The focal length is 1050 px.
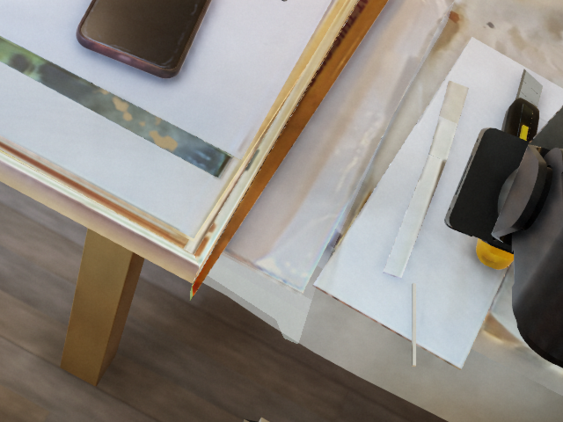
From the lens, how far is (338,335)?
0.771m

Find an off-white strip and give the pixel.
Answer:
(418, 209)

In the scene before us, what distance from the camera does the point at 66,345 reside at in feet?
4.718

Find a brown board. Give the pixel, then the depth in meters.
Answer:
[350, 36], 0.790 meters

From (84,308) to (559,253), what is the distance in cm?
93.4

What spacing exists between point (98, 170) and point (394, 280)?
206 mm

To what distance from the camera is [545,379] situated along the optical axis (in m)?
0.709

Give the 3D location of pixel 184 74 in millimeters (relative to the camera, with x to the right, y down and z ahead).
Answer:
(-66, -93, 714)

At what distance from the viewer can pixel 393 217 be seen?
721mm

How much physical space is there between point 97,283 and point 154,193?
0.642 m

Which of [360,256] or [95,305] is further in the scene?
[95,305]

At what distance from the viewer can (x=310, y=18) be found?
0.777 meters

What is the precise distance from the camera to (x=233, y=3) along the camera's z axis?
76.3cm

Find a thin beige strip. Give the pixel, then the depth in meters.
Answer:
(413,344), 0.669 meters

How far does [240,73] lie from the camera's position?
28.68 inches

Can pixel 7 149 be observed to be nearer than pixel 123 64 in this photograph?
Yes

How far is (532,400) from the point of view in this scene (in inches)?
28.95

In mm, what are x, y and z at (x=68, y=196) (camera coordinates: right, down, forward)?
(-127, -9, 622)

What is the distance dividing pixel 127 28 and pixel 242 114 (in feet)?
0.321

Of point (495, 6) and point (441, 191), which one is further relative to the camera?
point (495, 6)
